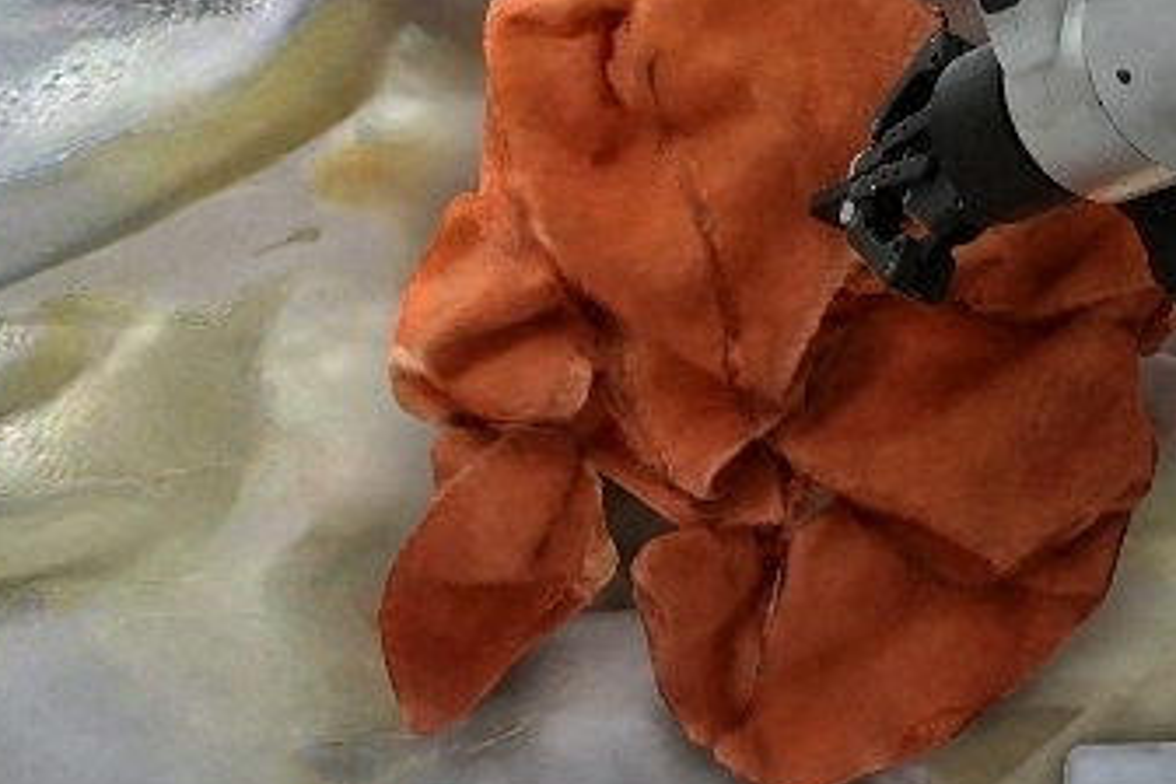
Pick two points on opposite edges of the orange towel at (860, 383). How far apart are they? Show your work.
Real size ≈ 36.3 cm
Edges: (403, 304), (1154, 434)
Size in pixels = √((1154 - 403)² + (434 - 304)²) = 762 px
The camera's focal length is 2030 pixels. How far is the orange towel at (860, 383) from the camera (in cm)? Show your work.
Distance = focal length × real size / size in pixels = 2030 × 36.3 / 762 = 96.7 cm
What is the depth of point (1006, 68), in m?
0.761
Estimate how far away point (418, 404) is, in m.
0.997
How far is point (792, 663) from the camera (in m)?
0.970
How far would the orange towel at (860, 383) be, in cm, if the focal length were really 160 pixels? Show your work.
Distance = focal length × real size / size in pixels = 160 × 36.3 / 762 = 7.6 cm
